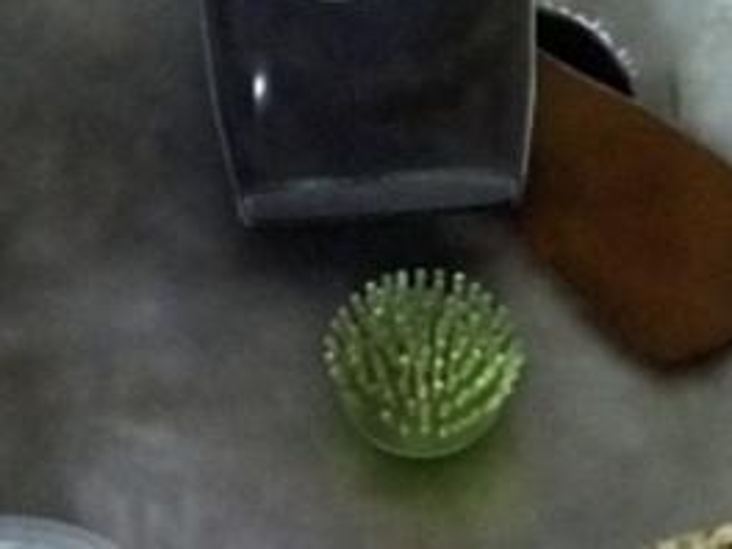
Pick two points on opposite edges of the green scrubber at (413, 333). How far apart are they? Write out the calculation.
Real span: about 6.1 cm
Edges: (384, 274), (468, 443)
Span in pixels = sqrt((468 - 384)^2 + (443 - 274)^2) = 189 px
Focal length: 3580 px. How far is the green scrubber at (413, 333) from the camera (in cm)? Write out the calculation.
Distance from the camera = focal length * real span / span in pixels = 3580 * 6.1 / 189 = 115.5 cm
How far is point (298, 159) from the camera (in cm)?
116.4
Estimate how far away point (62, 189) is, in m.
1.200
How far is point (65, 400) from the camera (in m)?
1.148
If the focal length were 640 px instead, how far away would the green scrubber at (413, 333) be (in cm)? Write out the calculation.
Distance from the camera = focal length * real span / span in pixels = 640 * 6.1 / 189 = 20.7 cm
